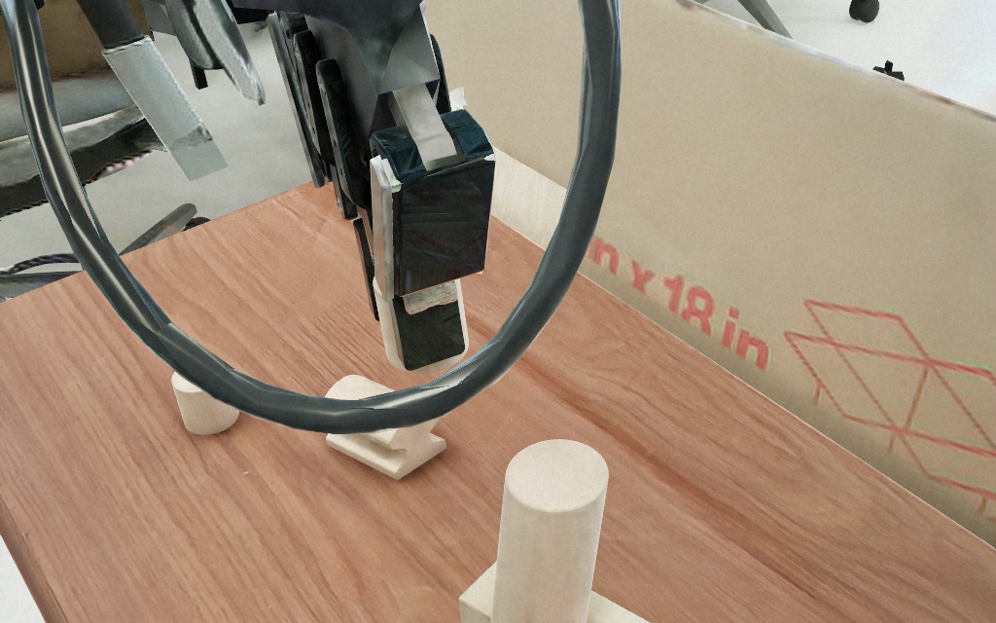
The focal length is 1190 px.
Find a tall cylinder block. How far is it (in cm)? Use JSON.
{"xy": [552, 483], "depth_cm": 35.5}
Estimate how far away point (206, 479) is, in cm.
58.6
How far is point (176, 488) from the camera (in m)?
0.583
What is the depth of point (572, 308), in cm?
67.9
